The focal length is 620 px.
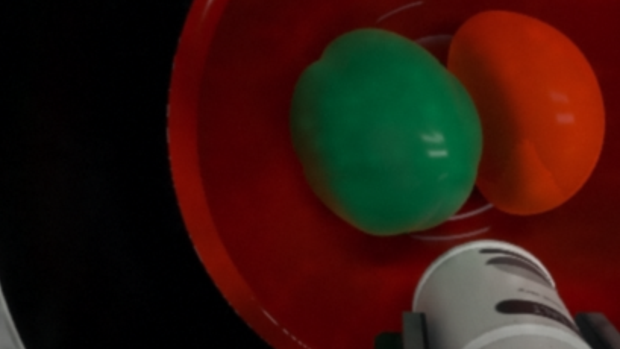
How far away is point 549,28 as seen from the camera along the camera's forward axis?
16.8 centimetres

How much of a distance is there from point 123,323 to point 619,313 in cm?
14.7

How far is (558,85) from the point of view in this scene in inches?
6.16

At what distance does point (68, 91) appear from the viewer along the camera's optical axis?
0.547 feet

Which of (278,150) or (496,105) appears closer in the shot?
(496,105)

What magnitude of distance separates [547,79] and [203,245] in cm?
10.4

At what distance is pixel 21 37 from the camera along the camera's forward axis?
13.9 cm

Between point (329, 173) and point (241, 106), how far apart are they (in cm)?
3.5

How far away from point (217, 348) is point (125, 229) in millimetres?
54

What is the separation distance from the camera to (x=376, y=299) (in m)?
0.207

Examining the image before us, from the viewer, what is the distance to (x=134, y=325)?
185 mm

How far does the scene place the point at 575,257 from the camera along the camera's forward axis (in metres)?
0.201

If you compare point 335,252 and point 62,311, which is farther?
point 335,252

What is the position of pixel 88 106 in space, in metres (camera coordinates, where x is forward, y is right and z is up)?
(0.180, -0.060, 0.018)

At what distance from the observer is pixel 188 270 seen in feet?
0.744

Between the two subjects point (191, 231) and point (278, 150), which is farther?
point (278, 150)

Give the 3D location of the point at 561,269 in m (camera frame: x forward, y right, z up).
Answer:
(0.202, 0.085, -0.032)
